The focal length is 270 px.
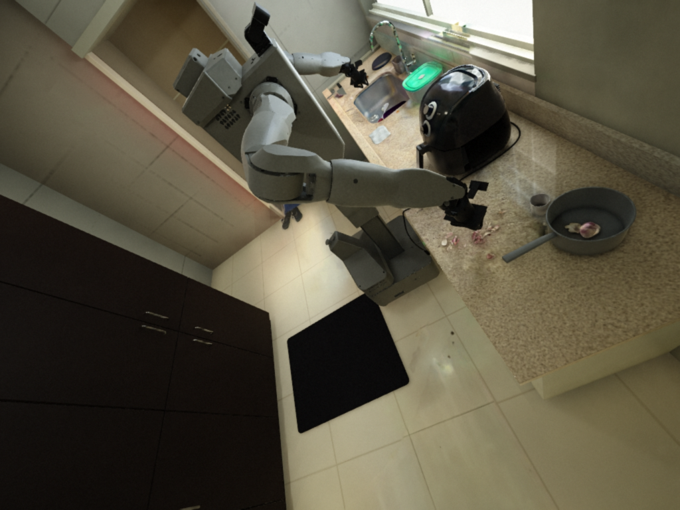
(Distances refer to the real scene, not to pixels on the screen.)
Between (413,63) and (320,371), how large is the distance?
2178mm

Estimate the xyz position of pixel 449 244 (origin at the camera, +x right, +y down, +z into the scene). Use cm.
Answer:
(39.3, -3.9, 95.7)

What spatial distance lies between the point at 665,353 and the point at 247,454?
2129mm

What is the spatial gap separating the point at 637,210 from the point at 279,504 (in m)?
2.161

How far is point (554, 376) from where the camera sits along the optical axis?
80.0 centimetres

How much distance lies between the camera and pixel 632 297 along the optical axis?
0.630 m

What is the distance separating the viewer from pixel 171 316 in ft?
5.485

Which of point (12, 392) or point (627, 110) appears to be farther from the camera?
point (12, 392)

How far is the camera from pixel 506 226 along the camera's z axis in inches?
34.44

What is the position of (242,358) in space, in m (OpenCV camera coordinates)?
(-0.719, 0.763, 1.951)

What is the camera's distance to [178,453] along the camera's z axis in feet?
4.278

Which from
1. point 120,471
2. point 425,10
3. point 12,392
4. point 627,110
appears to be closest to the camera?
point 627,110

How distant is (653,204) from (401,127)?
3.559ft

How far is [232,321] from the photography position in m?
2.070

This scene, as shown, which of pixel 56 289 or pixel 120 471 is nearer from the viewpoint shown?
pixel 120 471

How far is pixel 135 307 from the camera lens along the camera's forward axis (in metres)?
1.516

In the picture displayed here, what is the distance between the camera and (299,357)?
217.9 centimetres
